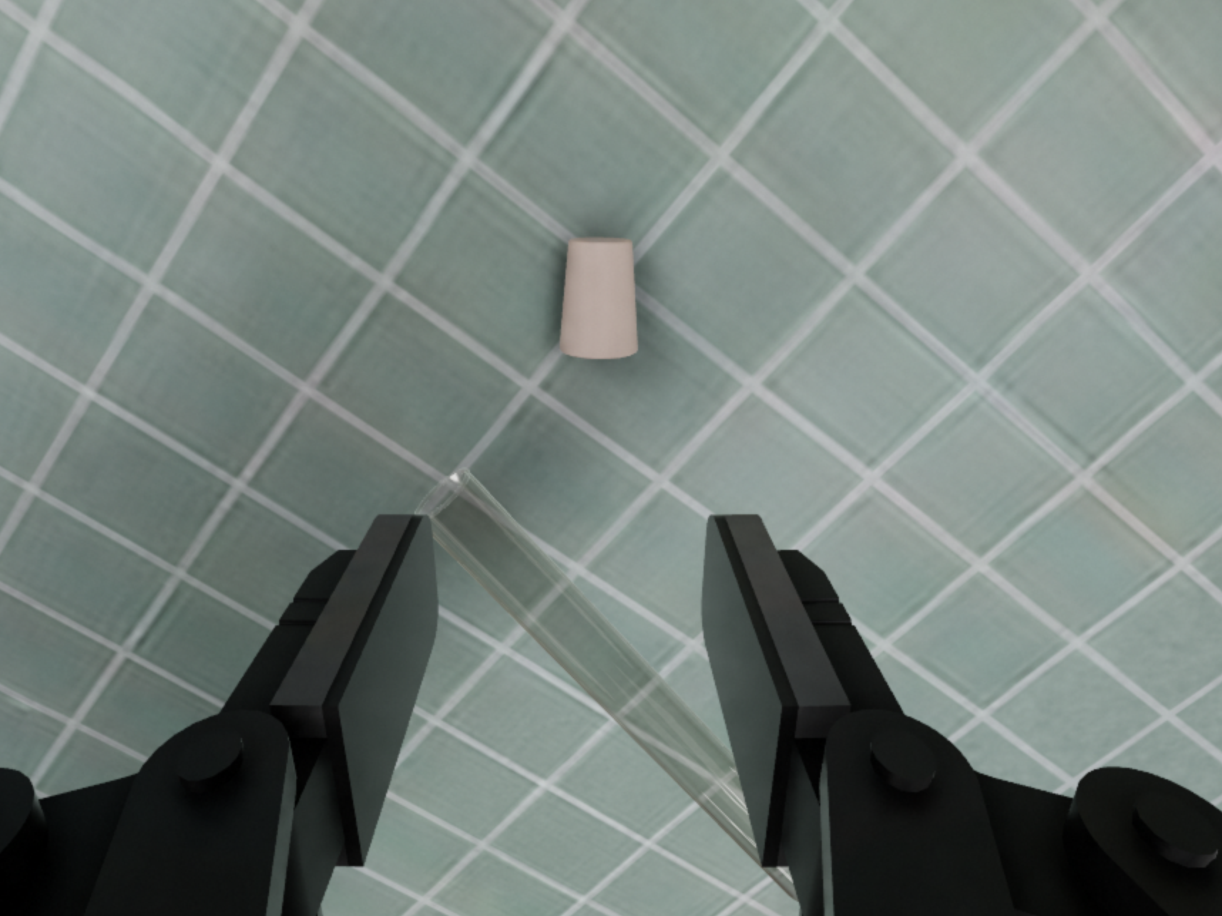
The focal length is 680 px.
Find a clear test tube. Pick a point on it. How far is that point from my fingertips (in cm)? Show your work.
Where the fingertips would meet: at (568, 588), depth ≈ 9.9 cm
Clear test tube: at (661, 710), depth ≈ 20.3 cm
Ahead = object depth - fingertip depth = 20.3 - 9.9 = 10.4 cm
Right of the fingertips ≈ 2.5 cm
Down from the fingertips ≈ 7.0 cm
Straight-line distance = sqrt(ahead^2 + right^2 + down^2) = sqrt(10.4^2 + 2.5^2 + 7.0^2) = 12.8 cm
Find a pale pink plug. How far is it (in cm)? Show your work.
Location: (587, 334)
Opposite edges: (598, 238), (598, 358)
Size in pixels = 358 - 238 = 120 px
Physical size ≈ 2.8 cm
Distance from the camera = focal length * physical size / size in pixels = 680 * 2.8 / 120 = 15.9 cm
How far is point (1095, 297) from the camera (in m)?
0.177
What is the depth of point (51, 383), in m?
0.187
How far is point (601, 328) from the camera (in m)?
0.161
